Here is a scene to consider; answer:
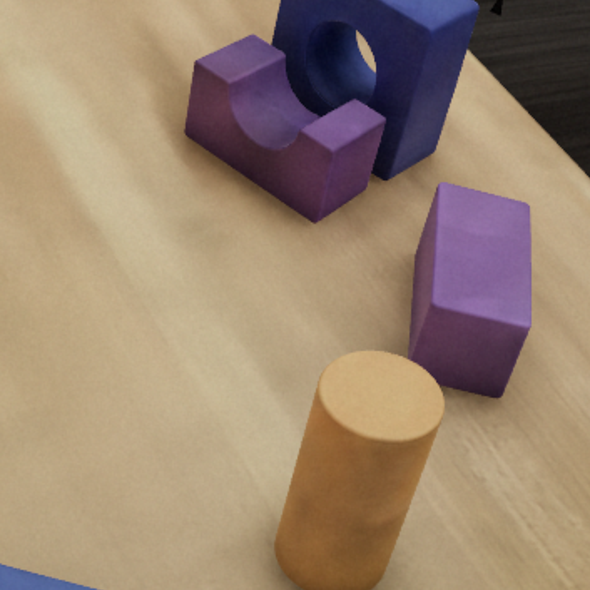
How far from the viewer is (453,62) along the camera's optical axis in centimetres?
60.2

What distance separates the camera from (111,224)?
22.10 inches

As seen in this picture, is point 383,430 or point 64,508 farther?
point 64,508

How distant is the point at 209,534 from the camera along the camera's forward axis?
453mm

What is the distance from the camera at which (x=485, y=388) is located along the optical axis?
52.4cm

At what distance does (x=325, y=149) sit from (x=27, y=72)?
5.94 inches

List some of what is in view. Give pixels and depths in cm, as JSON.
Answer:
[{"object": "purple block", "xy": [477, 234], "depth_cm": 53.8}, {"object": "light orange cylinder", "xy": [353, 542], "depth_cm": 42.2}, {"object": "purple arch", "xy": [269, 132], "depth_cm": 59.5}]

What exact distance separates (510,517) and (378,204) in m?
0.174

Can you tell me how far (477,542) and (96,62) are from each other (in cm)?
29.8

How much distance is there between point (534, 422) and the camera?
0.523 metres

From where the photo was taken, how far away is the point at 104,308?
0.524 metres

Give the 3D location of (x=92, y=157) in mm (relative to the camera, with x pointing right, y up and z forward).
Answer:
(-85, 57, 592)

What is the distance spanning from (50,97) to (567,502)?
287 mm

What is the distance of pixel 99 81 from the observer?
635 millimetres

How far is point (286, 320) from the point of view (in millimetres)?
539

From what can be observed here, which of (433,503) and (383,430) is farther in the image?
(433,503)

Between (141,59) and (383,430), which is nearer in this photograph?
(383,430)

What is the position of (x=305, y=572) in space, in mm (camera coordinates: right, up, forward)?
(3, -88, 436)
